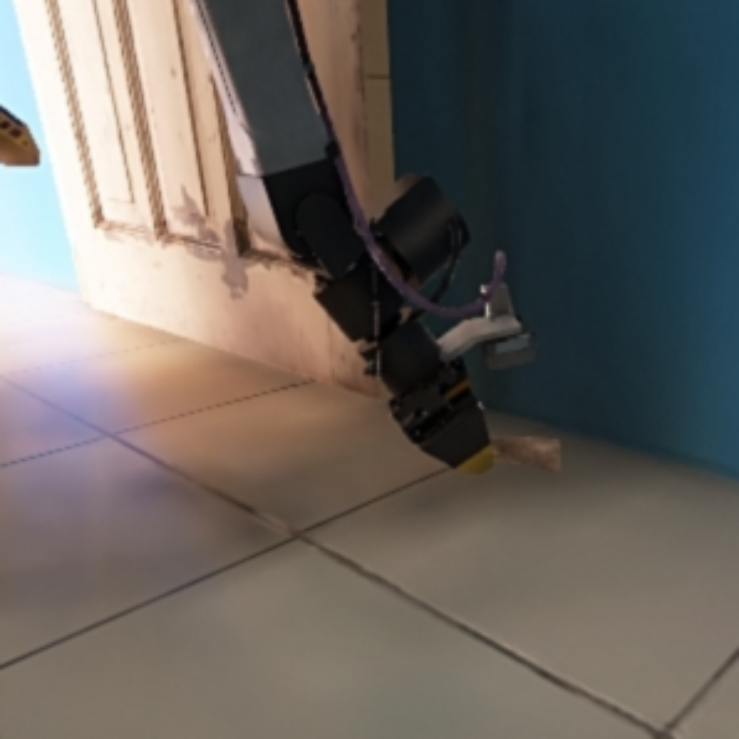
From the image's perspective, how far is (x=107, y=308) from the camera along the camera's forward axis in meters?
1.381

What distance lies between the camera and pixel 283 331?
3.100 feet

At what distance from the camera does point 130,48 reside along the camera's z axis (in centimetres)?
108.9

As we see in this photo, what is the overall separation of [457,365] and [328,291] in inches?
4.68

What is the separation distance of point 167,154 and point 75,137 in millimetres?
286

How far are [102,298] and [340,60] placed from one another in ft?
2.577

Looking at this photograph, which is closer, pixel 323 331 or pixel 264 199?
pixel 264 199

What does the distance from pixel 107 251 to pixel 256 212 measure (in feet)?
2.656

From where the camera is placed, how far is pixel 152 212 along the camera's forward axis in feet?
3.766

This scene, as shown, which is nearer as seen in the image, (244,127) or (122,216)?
(244,127)

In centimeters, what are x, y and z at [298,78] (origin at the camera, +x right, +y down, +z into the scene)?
(-4.1, -18.7, 53.6)

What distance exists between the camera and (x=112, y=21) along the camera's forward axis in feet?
3.565

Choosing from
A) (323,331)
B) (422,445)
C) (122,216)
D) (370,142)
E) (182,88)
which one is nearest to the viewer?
(422,445)

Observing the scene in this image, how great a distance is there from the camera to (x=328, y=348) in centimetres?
87.8

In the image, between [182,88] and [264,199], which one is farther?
[182,88]

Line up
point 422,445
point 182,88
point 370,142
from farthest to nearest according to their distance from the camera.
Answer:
point 182,88 → point 370,142 → point 422,445

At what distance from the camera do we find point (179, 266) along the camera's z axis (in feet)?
3.681

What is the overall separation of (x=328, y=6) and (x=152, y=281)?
57.9 centimetres

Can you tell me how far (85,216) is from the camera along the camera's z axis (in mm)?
1344

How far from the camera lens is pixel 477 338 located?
59.4 cm

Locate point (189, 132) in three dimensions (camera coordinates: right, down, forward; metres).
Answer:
(-0.212, -0.283, 1.018)

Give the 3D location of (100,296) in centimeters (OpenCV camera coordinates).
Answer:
(-45.1, -11.3, 139.2)

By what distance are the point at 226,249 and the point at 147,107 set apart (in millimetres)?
242
